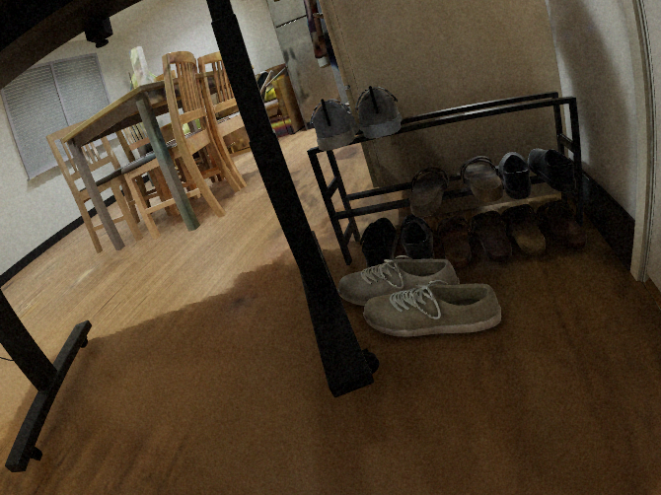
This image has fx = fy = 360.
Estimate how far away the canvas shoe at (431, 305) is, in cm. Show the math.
True span ≈ 9.9 cm
Edge pixels: (430, 281), (433, 334)
Span in pixels = √((433 - 430)² + (334 - 281)²) = 53 px
Depth = focal length · true span / span in pixels = 360 · 9.9 / 53 = 67.2 cm
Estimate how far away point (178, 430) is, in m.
0.549
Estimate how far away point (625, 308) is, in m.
0.542
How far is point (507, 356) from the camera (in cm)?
54.8
